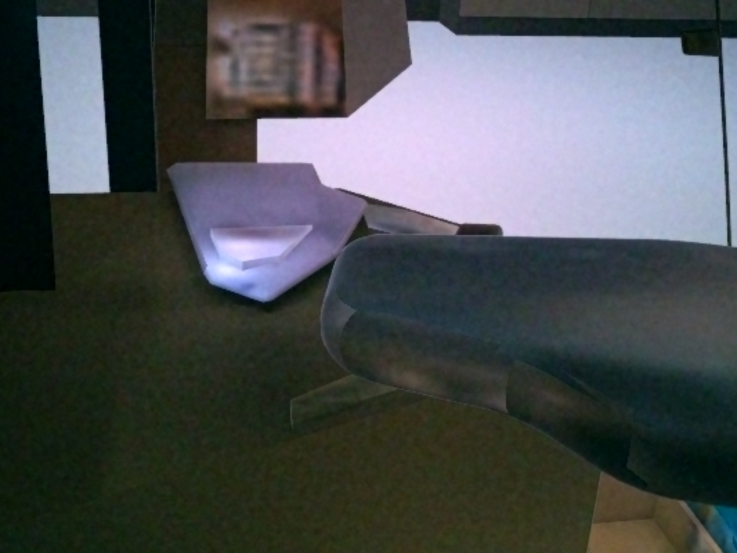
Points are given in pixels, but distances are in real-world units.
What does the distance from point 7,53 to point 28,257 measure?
0.135 meters

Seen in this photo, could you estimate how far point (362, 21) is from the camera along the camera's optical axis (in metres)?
0.903

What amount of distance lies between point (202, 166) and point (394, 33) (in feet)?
0.961

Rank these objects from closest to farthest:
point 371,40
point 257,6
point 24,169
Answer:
point 24,169, point 257,6, point 371,40

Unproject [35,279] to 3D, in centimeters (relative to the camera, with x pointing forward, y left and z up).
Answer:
(63.8, 22.0, -0.2)

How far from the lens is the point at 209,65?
0.843 metres

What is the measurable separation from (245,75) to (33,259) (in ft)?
0.976

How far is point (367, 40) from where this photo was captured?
3.020ft

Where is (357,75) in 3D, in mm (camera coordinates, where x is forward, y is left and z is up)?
(903, 10, 187)

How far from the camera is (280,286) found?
62.8 cm

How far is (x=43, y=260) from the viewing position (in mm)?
633

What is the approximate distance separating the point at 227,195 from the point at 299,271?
5.47 inches

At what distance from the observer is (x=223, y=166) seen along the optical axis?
2.719 ft

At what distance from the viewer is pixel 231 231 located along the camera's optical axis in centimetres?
68.3

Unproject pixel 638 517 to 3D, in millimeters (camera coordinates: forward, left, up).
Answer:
(1256, -347, -310)

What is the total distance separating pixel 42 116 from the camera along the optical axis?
1.941 ft

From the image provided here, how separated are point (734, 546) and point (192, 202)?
754 millimetres

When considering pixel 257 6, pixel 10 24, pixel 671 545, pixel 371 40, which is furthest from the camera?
pixel 671 545

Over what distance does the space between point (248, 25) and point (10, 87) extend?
29.8 cm

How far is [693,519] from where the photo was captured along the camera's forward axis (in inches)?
45.89

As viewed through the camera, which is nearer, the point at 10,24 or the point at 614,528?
the point at 10,24

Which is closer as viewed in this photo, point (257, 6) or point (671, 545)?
point (257, 6)

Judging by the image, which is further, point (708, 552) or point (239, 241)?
point (708, 552)
